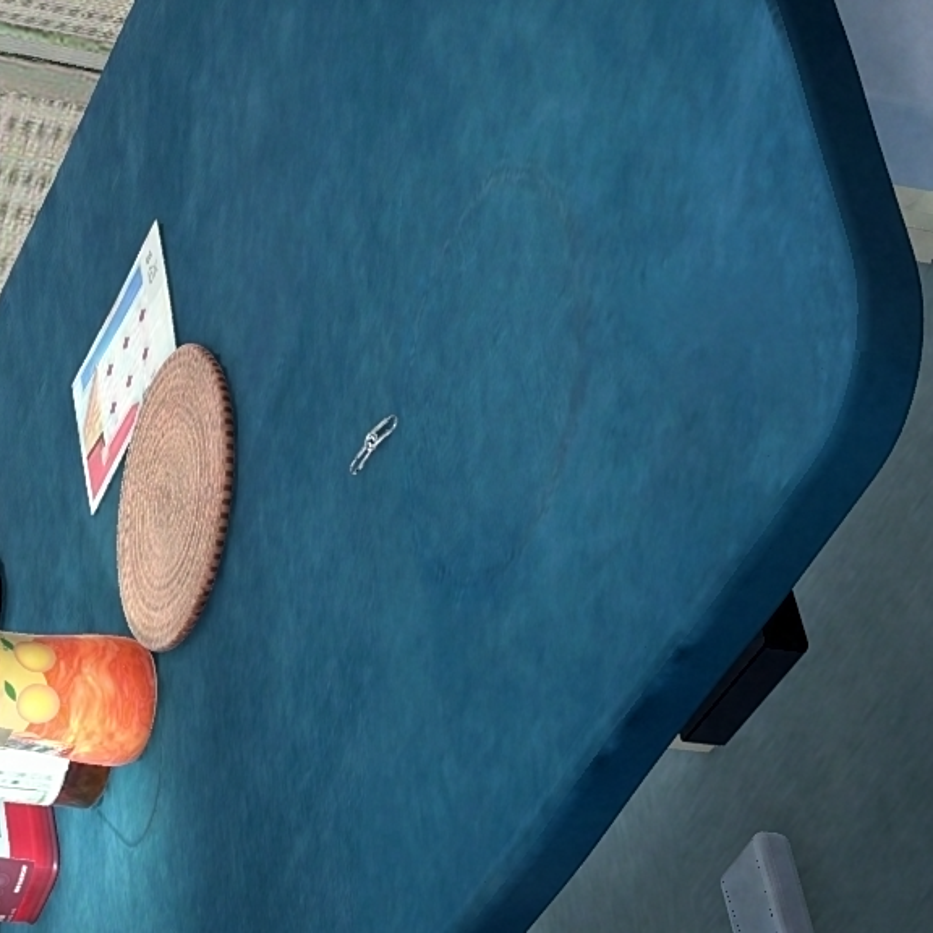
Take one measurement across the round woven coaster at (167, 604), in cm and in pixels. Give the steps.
Actual span ~ 15.5 cm
Edge pixels: (156, 651), (195, 343)
Span in the image = sqrt((195 - 156)**2 + (651 - 343)**2) = 310 px
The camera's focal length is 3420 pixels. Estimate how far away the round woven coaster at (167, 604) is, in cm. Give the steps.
Distance = focal length * actual span / span in the image = 3420 * 15.5 / 310 = 171.0 cm
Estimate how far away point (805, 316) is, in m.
1.155
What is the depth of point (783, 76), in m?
1.191
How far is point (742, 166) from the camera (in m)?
1.211
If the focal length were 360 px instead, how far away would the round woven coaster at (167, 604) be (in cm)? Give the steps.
Distance = focal length * actual span / span in the image = 360 * 15.5 / 310 = 18.0 cm
